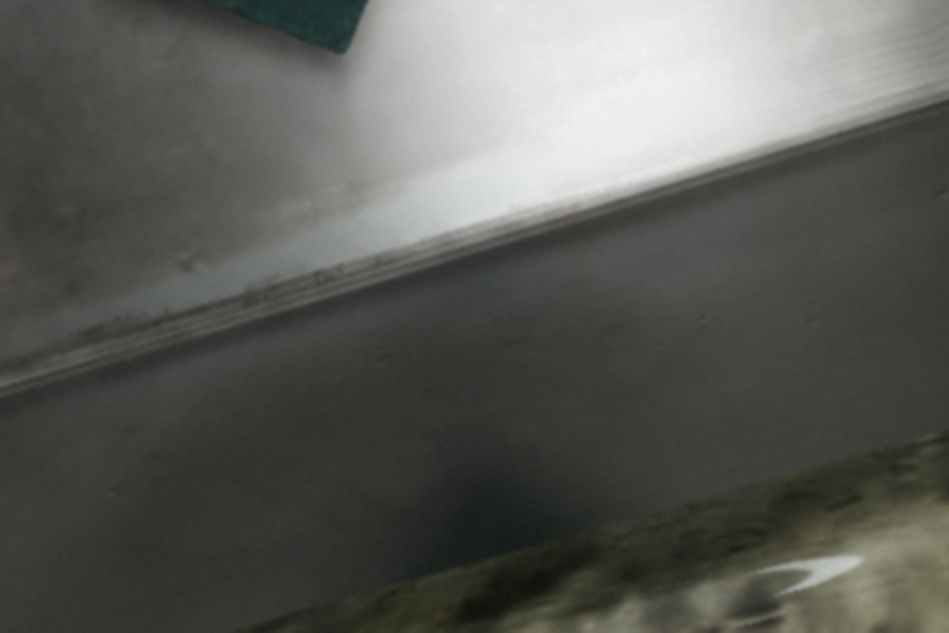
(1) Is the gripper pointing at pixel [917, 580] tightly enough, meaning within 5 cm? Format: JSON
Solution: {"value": false}
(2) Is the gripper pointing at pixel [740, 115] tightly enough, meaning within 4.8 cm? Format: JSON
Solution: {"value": false}
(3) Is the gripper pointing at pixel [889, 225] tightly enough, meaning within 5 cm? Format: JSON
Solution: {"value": false}
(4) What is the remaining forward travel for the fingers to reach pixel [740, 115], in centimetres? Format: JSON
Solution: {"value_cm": 18.9}
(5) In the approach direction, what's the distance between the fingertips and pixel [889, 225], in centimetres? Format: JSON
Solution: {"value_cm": 12.7}
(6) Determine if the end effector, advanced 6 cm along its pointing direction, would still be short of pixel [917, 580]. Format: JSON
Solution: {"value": false}
